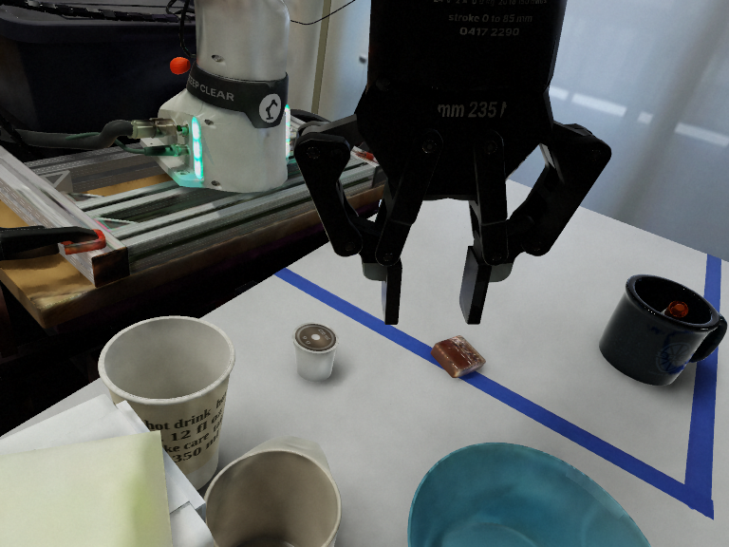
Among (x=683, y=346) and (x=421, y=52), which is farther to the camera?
(x=683, y=346)

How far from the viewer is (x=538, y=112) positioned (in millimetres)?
215

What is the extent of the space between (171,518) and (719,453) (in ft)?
1.80

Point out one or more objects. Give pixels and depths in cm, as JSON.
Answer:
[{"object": "dark mug", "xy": [653, 357], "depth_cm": 59.1}, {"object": "small brown packet", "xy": [451, 350], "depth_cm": 57.8}, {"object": "coffee pod", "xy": [316, 348], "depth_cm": 49.9}]

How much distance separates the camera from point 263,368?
1.733 feet

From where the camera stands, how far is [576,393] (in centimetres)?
57.9

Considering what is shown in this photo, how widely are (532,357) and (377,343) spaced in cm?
18.9

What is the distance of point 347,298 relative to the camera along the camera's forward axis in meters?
0.65

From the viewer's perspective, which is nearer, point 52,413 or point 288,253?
point 52,413

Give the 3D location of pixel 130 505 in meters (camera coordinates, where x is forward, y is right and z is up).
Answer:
(0.237, -0.107, -0.106)

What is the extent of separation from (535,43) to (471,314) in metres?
0.14

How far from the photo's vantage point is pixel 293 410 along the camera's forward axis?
491mm

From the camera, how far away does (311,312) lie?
616mm

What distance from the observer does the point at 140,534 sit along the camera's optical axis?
8.95 inches

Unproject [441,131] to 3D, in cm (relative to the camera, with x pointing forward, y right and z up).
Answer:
(21.7, 3.2, 5.9)

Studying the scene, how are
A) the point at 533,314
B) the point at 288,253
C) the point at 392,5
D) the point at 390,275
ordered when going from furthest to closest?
the point at 288,253
the point at 533,314
the point at 390,275
the point at 392,5

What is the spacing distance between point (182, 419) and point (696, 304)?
1.923ft

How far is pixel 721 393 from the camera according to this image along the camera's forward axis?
62.3 cm
